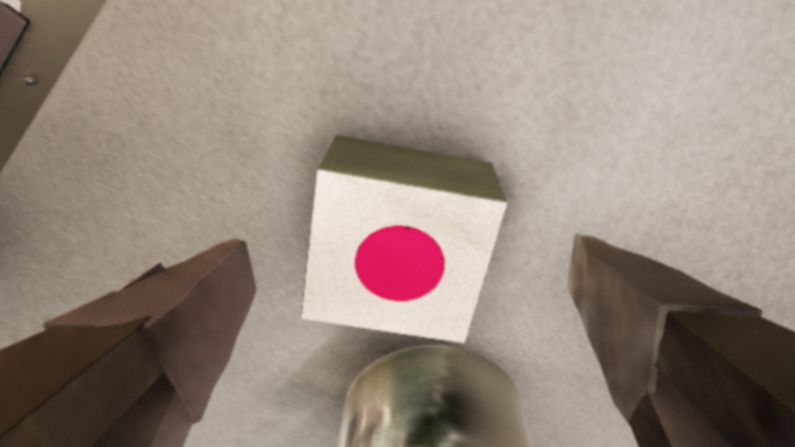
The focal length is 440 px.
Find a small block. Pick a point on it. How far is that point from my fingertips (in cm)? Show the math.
Where the fingertips would meet: at (408, 251), depth ≈ 9.0 cm
Small block: at (410, 205), depth ≈ 8.5 cm
Ahead = object depth - fingertip depth = 8.5 - 9.0 = -0.5 cm
Right of the fingertips ≈ 0.0 cm
Down from the fingertips ≈ -1.0 cm
Distance = sqrt(ahead^2 + right^2 + down^2) = sqrt((-0.5)^2 + 0.0^2 + (-1.0)^2) = 1.1 cm
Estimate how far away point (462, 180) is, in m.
0.090
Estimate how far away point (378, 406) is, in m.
0.112
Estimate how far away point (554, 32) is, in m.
0.093
